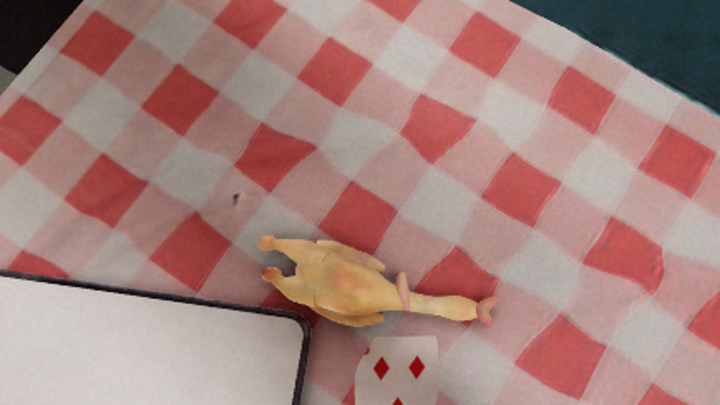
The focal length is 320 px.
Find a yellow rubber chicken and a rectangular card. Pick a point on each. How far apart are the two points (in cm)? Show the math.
Yellow rubber chicken: at (319, 279), depth ≈ 18.3 cm
Rectangular card: at (412, 367), depth ≈ 20.8 cm
Gap across the image ≈ 8.1 cm
Depth gap = 20.8 - 18.3 = 2.5 cm
Distance = √(gap across the image² + depth gap²) = √(8.1² + 2.5²) = 8.5 cm
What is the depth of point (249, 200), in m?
0.23
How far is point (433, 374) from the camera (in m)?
0.21
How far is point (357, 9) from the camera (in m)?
0.25
